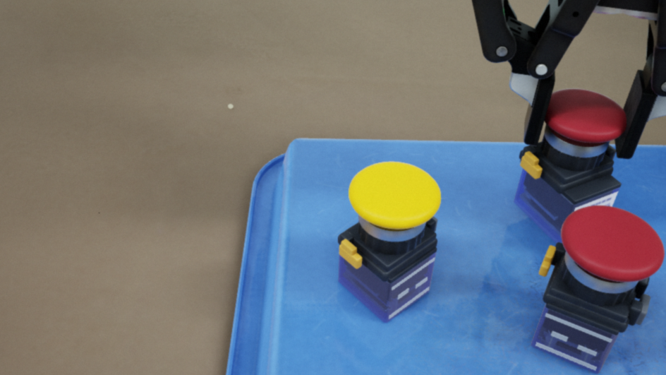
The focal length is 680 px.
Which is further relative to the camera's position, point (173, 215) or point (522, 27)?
point (173, 215)

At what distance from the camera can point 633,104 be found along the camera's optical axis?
310 mm

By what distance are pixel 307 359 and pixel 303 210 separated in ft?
0.31

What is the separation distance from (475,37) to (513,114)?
112 mm

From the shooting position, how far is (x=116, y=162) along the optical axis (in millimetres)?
457

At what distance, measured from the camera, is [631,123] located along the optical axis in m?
0.31

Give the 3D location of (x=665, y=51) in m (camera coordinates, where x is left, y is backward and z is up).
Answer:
(-0.137, -0.280, 0.056)

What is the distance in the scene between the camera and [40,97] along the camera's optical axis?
511mm

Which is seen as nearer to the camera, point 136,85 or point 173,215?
point 173,215

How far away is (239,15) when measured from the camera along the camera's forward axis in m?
0.61

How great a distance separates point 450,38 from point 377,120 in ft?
0.46

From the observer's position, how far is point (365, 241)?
30.3 cm

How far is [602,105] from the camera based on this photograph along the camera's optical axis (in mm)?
324

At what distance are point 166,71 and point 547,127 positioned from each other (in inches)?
12.73

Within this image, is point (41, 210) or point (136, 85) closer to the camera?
point (41, 210)

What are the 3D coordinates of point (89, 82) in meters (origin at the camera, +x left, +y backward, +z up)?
(0.189, -0.528, 0.082)

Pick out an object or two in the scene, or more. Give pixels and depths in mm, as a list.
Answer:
- red button [623,258]: 264 mm
- yellow button [407,210]: 282 mm

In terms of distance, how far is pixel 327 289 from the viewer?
0.34 m
